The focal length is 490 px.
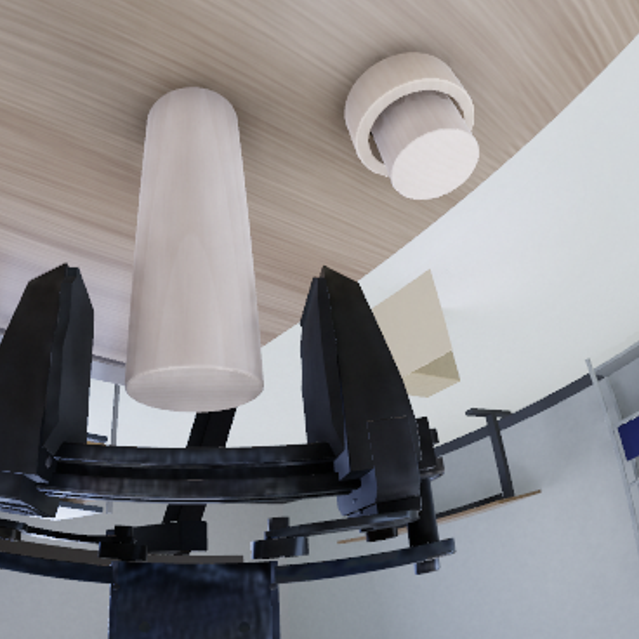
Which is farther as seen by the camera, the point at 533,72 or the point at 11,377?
the point at 533,72

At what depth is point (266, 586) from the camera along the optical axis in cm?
7.7

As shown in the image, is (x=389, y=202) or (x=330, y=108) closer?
(x=330, y=108)

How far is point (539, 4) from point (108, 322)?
0.246m

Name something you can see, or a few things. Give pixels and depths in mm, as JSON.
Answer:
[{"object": "ring", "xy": [424, 77], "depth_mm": 129}, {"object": "long cylinder", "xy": [176, 349], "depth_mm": 91}]

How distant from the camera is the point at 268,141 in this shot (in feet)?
0.519

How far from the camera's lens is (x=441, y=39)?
0.439 ft

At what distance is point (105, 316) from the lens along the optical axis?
9.56 inches

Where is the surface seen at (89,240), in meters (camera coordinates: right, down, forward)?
(-0.096, -0.031, 0.187)

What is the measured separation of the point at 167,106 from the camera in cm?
12.8

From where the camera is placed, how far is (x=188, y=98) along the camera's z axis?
129 mm

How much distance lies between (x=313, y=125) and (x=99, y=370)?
0.724 ft

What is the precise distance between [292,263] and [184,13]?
0.129 metres

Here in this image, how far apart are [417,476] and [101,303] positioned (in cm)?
19.3

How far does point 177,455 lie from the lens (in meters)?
0.091

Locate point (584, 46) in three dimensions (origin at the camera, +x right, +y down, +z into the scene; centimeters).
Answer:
(10.4, -8.8, 14.5)

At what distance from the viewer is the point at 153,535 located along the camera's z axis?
0.972ft

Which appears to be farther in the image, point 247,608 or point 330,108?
point 330,108
